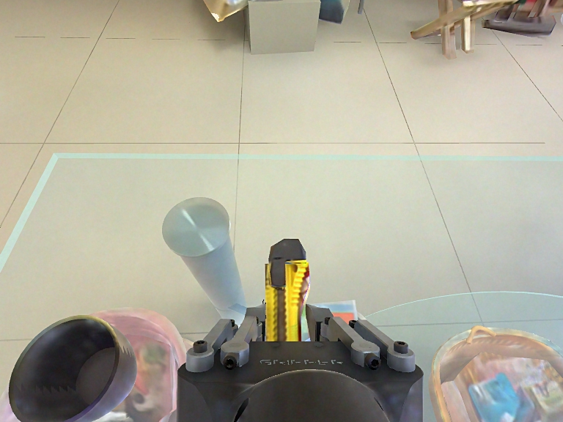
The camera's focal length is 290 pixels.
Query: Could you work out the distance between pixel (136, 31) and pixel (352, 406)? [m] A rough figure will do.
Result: roughly 1.58 m
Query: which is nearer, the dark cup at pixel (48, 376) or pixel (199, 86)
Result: the dark cup at pixel (48, 376)
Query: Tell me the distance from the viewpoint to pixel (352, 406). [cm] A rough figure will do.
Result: roughly 7 cm
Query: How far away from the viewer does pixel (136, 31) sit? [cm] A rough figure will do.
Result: roughly 125 cm
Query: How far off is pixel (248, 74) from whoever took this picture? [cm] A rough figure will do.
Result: roughly 113 cm
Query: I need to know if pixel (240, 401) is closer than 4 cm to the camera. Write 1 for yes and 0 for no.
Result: 0
